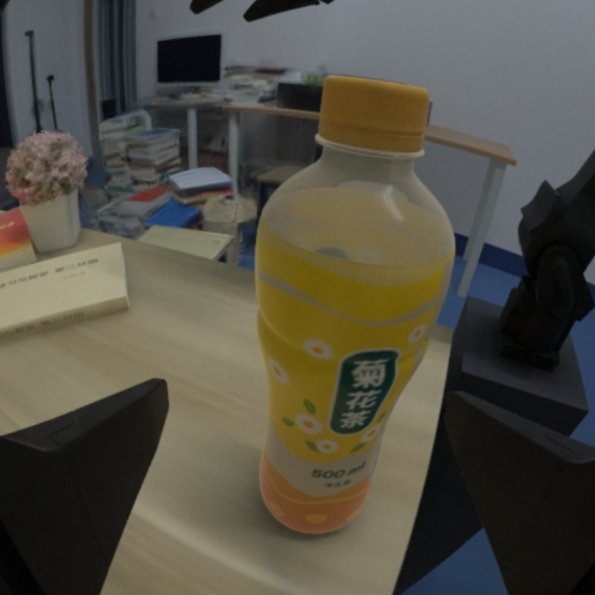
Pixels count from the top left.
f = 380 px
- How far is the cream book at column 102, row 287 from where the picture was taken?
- Approx. 35.9 cm
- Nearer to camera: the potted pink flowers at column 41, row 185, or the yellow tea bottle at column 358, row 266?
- The yellow tea bottle
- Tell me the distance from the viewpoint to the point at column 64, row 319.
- Approx. 32.8 cm
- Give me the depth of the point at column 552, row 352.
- Approx. 31.9 cm
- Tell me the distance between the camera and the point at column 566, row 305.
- Approx. 26.5 cm
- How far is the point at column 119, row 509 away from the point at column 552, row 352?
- Approx. 38.6 cm
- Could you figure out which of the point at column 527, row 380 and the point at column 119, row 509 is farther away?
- The point at column 527, row 380
